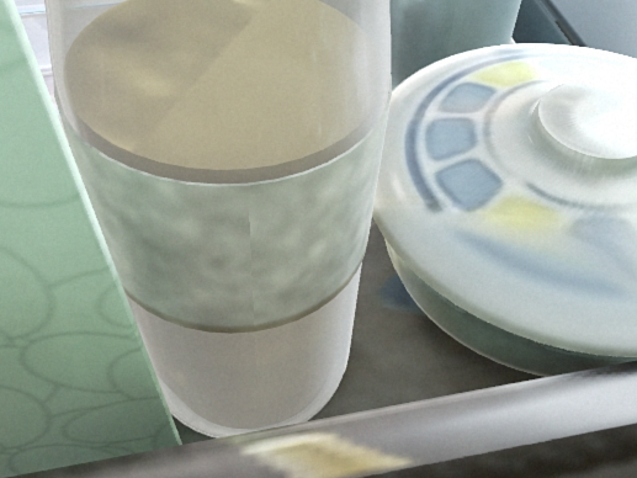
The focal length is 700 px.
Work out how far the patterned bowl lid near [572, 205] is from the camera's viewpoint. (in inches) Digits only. 8.8
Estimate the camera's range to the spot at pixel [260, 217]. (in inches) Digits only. 6.1
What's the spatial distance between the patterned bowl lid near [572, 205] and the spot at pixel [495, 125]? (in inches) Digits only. 1.7
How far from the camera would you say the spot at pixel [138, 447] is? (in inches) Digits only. 8.6
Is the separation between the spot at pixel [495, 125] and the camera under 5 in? No
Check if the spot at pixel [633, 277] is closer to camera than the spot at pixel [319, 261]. No
